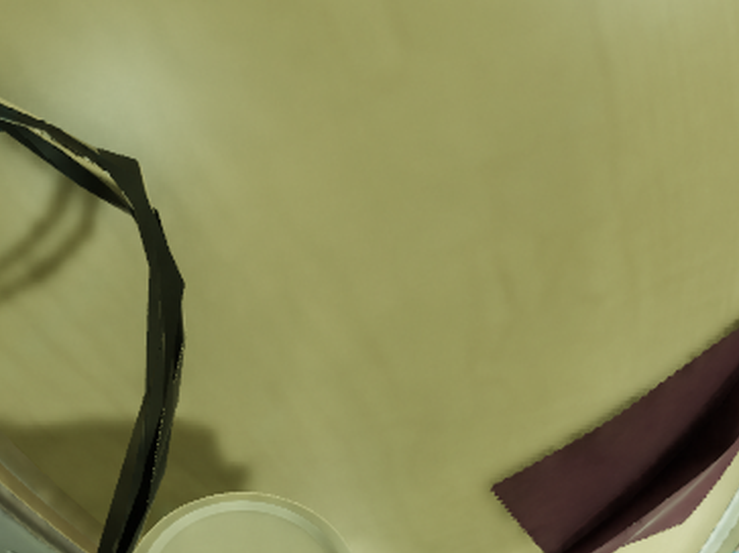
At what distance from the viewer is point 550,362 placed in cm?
14.9

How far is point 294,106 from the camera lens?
0.097 meters

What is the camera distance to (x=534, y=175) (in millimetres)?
114

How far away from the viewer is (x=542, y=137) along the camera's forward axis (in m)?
0.109

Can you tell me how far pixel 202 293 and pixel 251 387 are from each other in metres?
0.032

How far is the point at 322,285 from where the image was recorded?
121mm

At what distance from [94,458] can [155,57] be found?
0.407 feet

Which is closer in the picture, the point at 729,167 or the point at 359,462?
the point at 729,167

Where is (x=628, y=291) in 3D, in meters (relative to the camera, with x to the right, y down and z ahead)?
(0.074, 0.005, 0.139)

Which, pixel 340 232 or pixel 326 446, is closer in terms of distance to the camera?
pixel 340 232

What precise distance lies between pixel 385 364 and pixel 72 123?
9.5cm

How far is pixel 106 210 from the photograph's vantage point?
0.331ft

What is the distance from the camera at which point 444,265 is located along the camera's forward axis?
12.3 cm

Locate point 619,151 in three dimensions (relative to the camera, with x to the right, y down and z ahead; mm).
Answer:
(61, -28, 115)

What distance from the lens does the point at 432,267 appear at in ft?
0.403

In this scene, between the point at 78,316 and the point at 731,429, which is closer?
the point at 78,316

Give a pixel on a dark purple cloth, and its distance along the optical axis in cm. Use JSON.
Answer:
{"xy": [603, 505], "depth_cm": 20.8}
